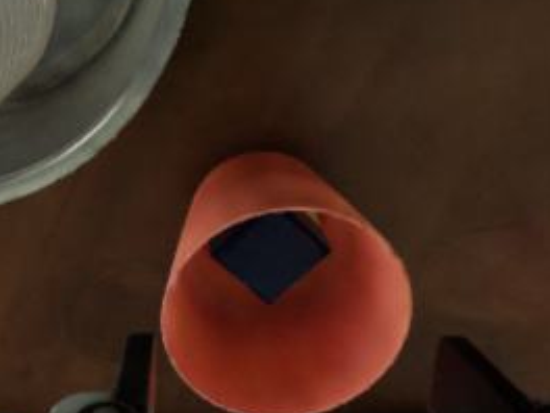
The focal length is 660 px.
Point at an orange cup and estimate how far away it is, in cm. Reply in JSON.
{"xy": [271, 349], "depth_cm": 24.6}
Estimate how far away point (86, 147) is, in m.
0.177
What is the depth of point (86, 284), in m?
0.293
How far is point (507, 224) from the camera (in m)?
0.281
